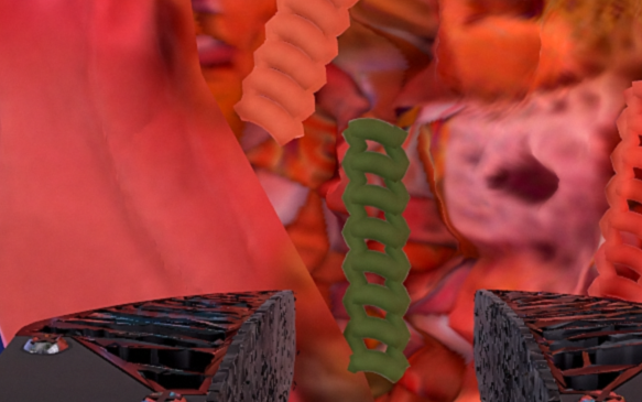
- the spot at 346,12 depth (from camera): 26.1 centimetres
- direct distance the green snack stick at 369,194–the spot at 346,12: 3.6 centimetres
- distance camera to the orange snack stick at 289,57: 25.9 centimetres
